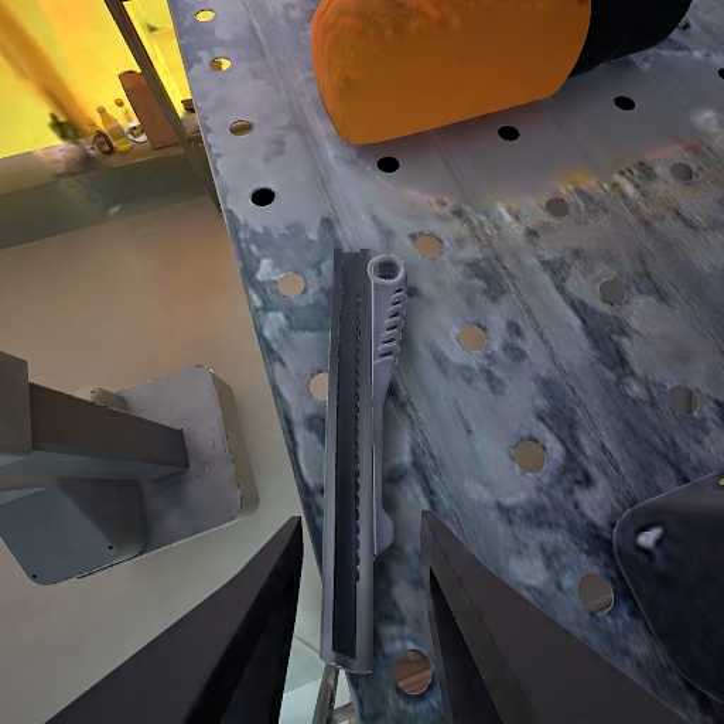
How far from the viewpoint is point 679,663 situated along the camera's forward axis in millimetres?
102

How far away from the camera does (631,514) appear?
0.383 feet

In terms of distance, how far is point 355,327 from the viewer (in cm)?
14.8

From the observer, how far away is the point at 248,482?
1.144 m

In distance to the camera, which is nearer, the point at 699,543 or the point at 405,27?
the point at 699,543

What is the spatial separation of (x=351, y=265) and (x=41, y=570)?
1.178 m

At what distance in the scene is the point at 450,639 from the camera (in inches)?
3.27

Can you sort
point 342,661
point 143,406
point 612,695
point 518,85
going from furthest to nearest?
point 143,406, point 518,85, point 342,661, point 612,695

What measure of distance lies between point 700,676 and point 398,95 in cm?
22.2

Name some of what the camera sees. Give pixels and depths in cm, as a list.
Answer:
- grey utility knife handle (354, 440): 13.3 cm

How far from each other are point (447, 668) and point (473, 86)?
0.215m

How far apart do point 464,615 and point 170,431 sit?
112.2cm

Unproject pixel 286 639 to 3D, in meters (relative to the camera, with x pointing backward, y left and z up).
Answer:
(-0.088, 0.019, -0.068)

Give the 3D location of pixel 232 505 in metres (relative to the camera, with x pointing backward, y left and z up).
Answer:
(-1.028, 0.373, -0.413)

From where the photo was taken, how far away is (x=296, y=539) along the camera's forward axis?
0.098 meters

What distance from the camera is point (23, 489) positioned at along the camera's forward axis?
2.550ft

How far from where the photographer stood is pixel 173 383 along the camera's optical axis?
1150 millimetres
